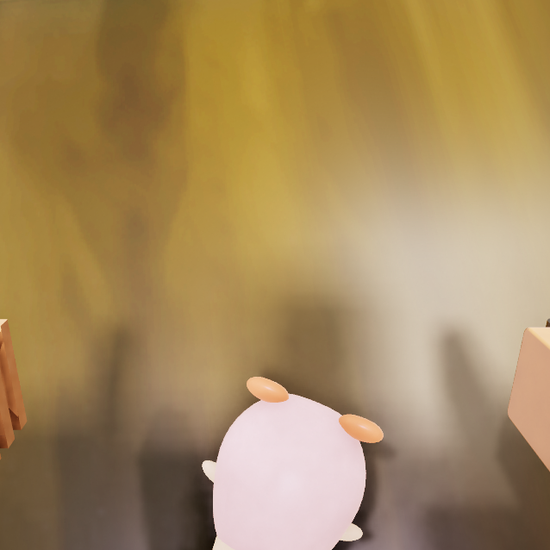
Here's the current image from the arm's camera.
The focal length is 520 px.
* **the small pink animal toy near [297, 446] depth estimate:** 8.6 centimetres
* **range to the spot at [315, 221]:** 13.5 centimetres
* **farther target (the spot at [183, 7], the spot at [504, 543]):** the spot at [183, 7]
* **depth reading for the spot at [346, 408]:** 11.5 centimetres
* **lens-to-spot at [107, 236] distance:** 13.5 centimetres
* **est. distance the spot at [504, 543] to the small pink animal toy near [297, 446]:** 5.2 centimetres
